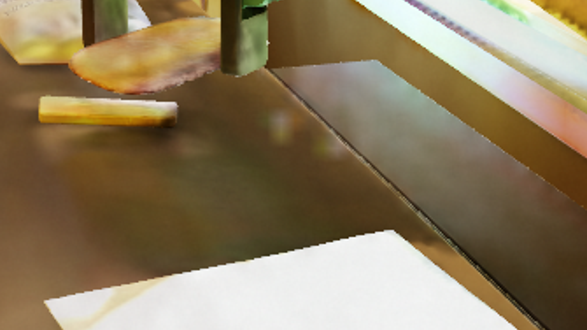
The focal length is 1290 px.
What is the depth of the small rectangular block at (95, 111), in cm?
80.4
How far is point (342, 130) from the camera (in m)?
1.68
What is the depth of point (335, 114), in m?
1.75
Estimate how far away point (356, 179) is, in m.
0.68
